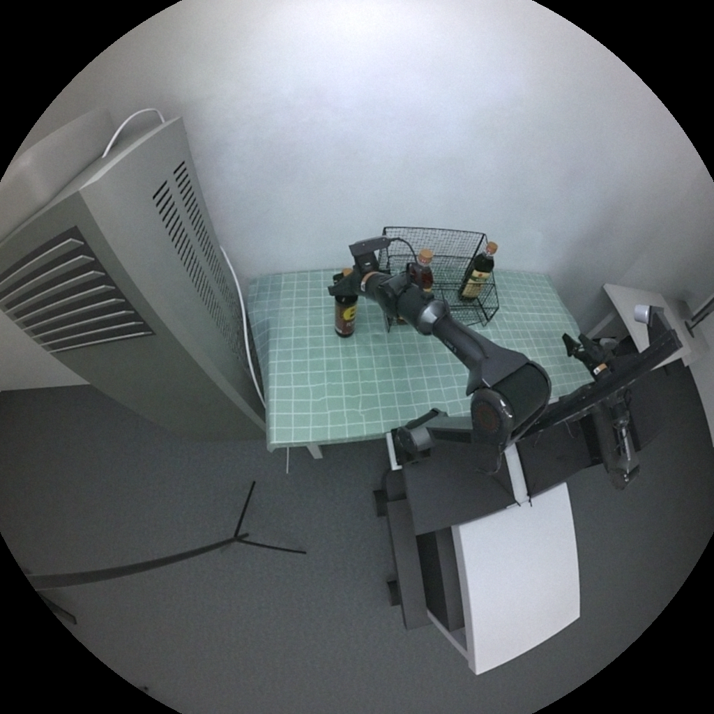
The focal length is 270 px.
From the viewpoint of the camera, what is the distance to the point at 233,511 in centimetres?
116.8

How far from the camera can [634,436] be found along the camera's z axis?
75.8cm

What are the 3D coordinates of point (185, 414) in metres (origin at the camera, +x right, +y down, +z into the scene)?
(-0.672, 0.225, 0.910)

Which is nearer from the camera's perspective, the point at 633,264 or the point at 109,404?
the point at 633,264

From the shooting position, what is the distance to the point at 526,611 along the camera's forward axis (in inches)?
16.58

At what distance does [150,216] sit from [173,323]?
0.707ft

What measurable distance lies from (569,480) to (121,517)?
2.86 m

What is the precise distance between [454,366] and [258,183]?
789 mm

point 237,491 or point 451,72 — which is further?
point 237,491

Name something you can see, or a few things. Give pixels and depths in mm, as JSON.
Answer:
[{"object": "dark seasoning bottle", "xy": [482, 272], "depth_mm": 752}, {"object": "black wire container", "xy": [383, 231], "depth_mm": 752}]

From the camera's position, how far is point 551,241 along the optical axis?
2.970ft

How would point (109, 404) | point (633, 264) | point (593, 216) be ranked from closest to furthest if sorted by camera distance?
point (593, 216)
point (633, 264)
point (109, 404)

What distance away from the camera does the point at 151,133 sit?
0.27m

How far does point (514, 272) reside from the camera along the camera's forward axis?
3.462ft

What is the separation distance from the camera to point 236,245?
796 millimetres

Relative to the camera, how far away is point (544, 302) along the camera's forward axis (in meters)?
0.99

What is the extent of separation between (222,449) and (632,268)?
273.2 centimetres

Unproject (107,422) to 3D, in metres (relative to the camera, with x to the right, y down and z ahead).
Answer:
(-1.702, 0.450, 1.283)
